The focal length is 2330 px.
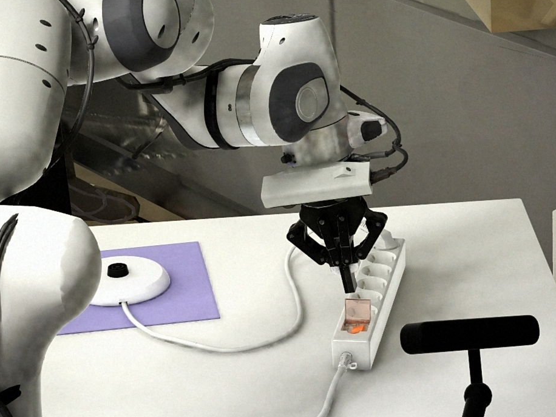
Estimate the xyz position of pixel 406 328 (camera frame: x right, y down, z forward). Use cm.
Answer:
(12.2, 11.4, 221.6)

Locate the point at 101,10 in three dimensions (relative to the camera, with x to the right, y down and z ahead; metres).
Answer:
(-0.175, -0.197, 2.309)

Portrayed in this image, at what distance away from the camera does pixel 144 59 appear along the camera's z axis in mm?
2321

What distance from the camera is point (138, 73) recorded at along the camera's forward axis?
2586 mm

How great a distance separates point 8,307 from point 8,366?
0.218ft

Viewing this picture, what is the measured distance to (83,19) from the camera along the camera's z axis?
2315 mm

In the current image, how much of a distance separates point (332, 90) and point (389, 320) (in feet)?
1.214

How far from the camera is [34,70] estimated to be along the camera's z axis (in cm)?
221.8

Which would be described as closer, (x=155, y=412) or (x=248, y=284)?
(x=155, y=412)

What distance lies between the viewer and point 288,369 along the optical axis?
2868mm

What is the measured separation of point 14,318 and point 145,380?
2.465 feet

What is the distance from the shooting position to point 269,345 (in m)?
2.934

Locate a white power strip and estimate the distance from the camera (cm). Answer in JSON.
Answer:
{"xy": [354, 343], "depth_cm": 284.3}

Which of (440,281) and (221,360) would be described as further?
(440,281)

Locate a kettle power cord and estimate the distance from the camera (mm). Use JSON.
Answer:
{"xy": [291, 250], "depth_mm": 3173}

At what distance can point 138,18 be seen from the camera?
2299 mm

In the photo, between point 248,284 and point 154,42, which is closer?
point 154,42

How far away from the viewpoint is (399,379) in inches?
111.45

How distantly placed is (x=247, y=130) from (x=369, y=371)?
36.4cm
